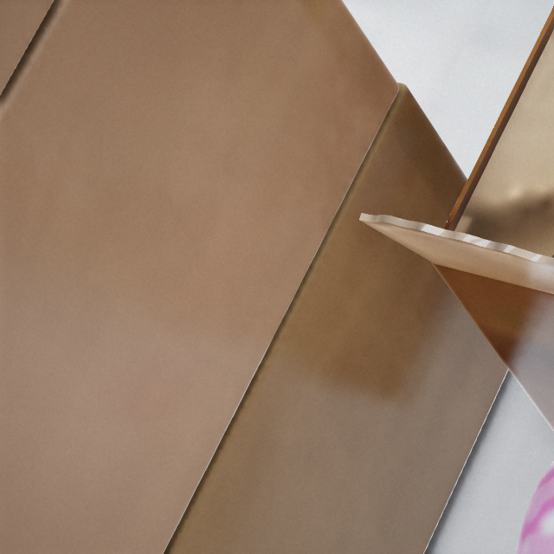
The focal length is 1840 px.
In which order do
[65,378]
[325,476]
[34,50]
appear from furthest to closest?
[325,476], [65,378], [34,50]

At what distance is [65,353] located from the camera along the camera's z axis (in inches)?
18.40

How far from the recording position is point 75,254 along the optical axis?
46.3 cm

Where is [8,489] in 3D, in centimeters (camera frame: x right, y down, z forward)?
(-6.7, 5.3, 46.0)

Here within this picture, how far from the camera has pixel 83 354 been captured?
0.474 m

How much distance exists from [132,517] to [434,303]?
6.08 inches

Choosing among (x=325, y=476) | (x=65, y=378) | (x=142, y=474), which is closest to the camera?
(x=65, y=378)

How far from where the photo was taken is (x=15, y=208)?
0.441m

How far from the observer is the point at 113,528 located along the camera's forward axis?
0.500 meters

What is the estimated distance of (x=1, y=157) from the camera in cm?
43.3

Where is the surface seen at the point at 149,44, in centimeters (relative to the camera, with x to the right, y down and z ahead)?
(-3.3, -5.9, 46.9)

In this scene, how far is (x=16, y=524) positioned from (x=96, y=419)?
0.118ft

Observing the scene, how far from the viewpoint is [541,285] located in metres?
0.503

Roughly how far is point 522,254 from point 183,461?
0.392 ft

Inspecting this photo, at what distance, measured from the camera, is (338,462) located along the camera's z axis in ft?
1.927

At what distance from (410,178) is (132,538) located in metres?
0.153

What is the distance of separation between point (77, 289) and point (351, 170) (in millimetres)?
122

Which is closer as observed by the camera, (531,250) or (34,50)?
(34,50)

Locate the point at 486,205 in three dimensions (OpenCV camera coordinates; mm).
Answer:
(62, -21, 541)

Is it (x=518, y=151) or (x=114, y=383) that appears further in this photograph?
(x=518, y=151)

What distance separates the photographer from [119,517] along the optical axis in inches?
19.70

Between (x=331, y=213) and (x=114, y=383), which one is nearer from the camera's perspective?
(x=114, y=383)

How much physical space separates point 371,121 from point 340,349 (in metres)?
0.072
